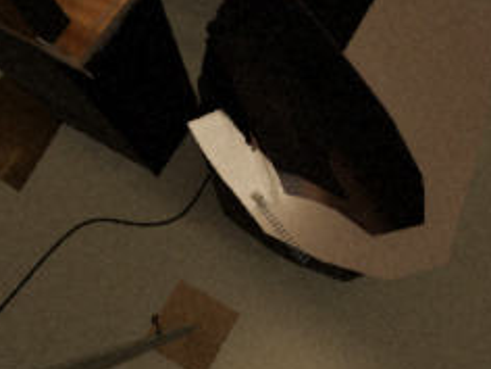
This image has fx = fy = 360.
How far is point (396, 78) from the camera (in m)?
0.554
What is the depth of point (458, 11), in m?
0.585
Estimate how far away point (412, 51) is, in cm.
56.6
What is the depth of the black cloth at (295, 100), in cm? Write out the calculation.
Real size ≈ 41.2 cm
Endpoints: (216, 14), (413, 227)
Apparent size = √((413 - 216)² + (227 - 14)²) = 290 px
Distance = focal length × real size / apparent size = 360 × 41.2 / 290 = 51.1 cm
